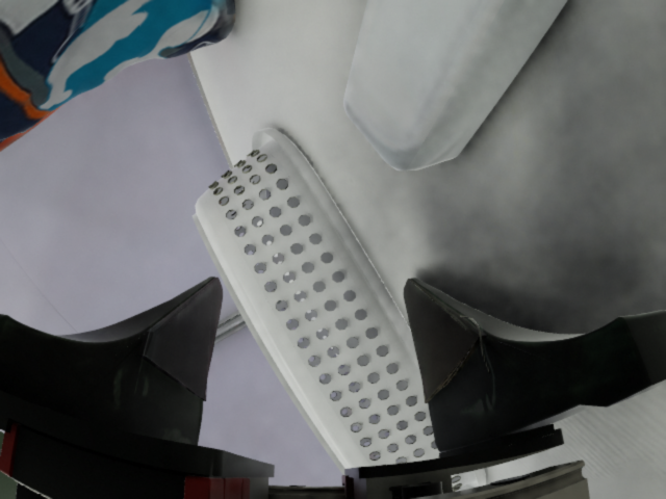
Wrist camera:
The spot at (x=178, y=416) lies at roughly 9.6 centimetres from the camera.
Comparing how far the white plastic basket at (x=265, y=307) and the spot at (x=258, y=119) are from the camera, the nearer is the white plastic basket at (x=265, y=307).
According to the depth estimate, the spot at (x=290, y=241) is 21.0 centimetres from the camera.
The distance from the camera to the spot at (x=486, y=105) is 6.5 centimetres.
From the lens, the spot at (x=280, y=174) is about 21.3 centimetres away.
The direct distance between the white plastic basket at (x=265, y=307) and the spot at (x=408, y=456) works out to 14.7 centimetres.
